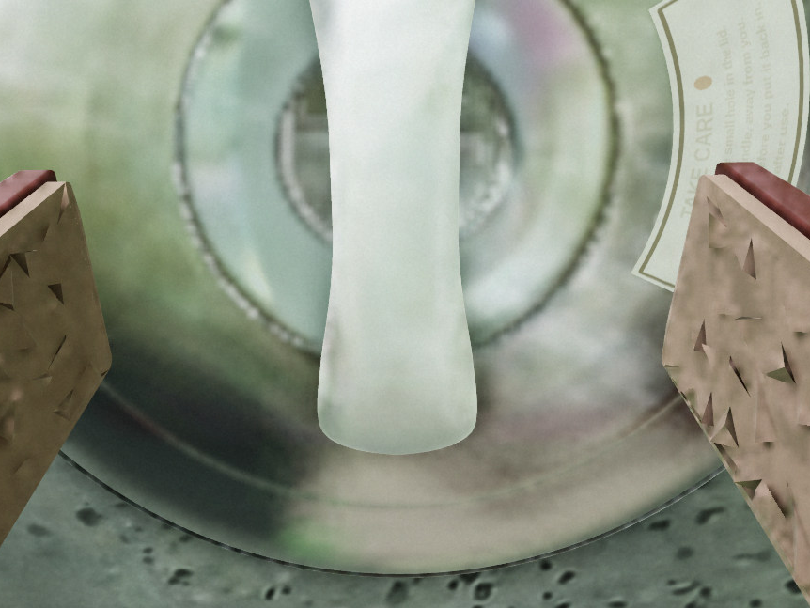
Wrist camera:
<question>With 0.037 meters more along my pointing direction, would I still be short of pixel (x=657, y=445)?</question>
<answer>Yep</answer>
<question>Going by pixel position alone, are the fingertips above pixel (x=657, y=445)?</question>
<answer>Yep</answer>
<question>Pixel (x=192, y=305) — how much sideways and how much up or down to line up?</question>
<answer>0.046 meters to the left; 0.050 meters down</answer>
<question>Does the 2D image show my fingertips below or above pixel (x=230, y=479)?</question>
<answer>Above</answer>
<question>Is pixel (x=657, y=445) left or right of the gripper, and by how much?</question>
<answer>0.074 meters to the right</answer>
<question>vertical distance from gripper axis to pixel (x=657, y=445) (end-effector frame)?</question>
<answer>0.094 meters down</answer>
